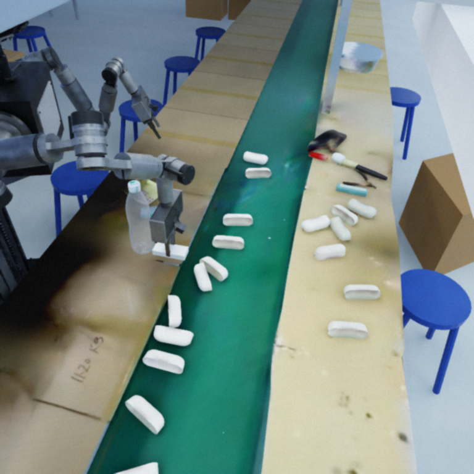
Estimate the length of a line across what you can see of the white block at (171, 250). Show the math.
Real size ≈ 10.8 cm
Endpoints: (153, 247), (187, 253)
Size in the image = sqrt((187 - 153)^2 + (253 - 247)^2) = 35 px
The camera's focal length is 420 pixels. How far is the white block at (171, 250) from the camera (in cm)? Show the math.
Depth = focal length * real size / size in the image = 420 * 10.8 / 35 = 129.6 cm
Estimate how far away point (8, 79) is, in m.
1.174
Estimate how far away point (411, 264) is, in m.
2.508
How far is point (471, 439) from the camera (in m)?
1.753
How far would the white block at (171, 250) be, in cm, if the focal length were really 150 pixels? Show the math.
Depth = focal length * real size / size in the image = 150 * 10.8 / 35 = 46.3 cm
